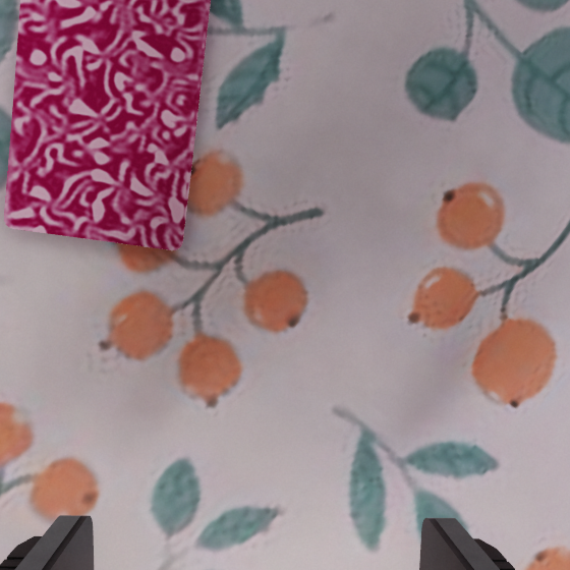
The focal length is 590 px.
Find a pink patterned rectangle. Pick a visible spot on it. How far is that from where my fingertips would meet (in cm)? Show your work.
Where the fingertips would meet: at (257, 547), depth: about 14.7 cm
Pink patterned rectangle: at (77, 140), depth: about 18.6 cm
Ahead = object depth - fingertip depth = 18.6 - 14.7 = 3.9 cm
Right of the fingertips: about -5.7 cm
Down from the fingertips: about -11.5 cm
Total distance = sqrt(ahead^2 + right^2 + down^2) = sqrt(3.9^2 + (-5.7)^2 + (-11.5)^2) = 13.4 cm
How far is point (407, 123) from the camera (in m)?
0.191
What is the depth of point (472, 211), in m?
0.195
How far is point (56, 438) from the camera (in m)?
0.201
